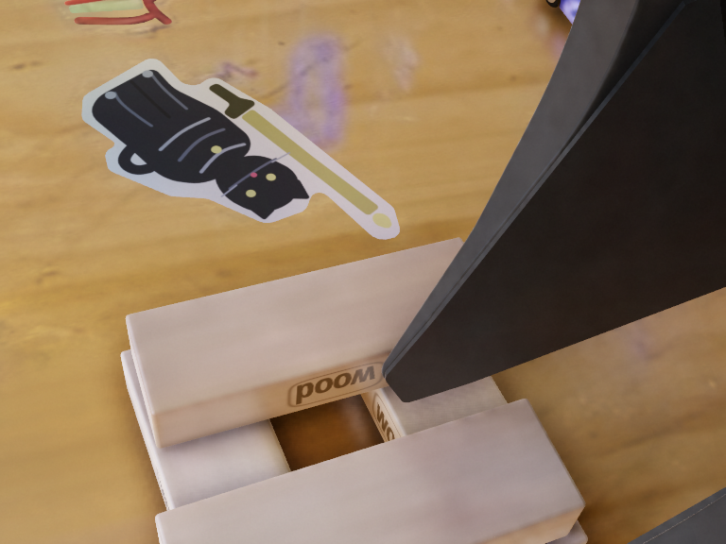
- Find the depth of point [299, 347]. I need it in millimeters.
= 198
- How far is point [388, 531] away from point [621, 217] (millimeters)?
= 69
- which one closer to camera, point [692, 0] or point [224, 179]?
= point [692, 0]
